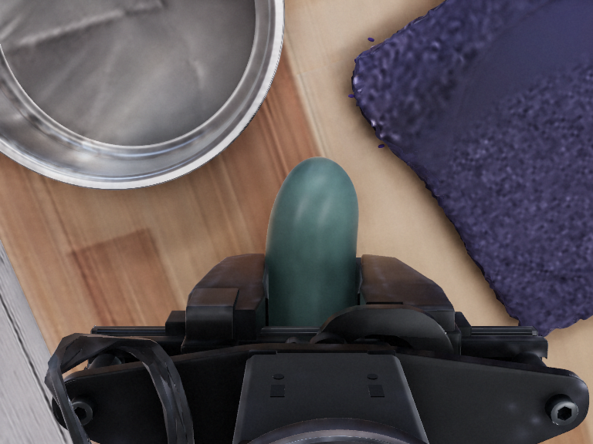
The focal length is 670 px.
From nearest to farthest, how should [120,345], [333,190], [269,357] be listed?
1. [120,345]
2. [269,357]
3. [333,190]

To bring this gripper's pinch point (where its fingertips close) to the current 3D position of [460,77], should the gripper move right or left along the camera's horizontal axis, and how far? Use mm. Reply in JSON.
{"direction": "right", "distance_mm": 43}

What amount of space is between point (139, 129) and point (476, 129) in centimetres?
10.4

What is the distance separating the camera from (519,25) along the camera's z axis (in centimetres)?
19.2

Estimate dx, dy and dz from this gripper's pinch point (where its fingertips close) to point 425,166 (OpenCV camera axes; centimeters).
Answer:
(3.5, -3.6, 1.2)

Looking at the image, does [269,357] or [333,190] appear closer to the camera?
[269,357]

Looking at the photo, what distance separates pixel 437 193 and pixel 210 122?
0.074 meters

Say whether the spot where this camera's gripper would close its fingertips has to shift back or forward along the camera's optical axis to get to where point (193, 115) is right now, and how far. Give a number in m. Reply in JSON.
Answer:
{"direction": "forward", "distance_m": 0.021}

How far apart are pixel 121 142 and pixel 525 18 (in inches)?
4.99

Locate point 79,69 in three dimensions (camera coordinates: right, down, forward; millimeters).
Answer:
(-67, -47, 208)

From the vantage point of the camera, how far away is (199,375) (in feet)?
0.411

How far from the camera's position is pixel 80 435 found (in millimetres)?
76

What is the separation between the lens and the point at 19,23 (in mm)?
205

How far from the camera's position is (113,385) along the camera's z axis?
4.95 inches

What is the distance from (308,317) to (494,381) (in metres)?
0.058

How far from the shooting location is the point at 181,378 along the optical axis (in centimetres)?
12.6

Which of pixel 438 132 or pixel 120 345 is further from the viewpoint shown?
pixel 438 132

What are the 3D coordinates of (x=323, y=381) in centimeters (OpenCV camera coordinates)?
(0.5, 2.7, 11.3)

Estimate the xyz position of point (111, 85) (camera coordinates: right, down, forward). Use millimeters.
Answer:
(-57, -43, 209)

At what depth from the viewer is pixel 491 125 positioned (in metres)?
0.200

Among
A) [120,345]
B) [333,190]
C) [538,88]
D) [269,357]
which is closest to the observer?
[120,345]

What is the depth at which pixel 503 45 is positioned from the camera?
19.4 cm

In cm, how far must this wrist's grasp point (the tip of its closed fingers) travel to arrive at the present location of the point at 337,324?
5.8

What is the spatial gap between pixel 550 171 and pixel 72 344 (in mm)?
160

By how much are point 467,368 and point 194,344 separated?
0.054 meters

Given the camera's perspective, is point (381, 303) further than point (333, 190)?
No

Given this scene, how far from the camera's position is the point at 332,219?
166 mm
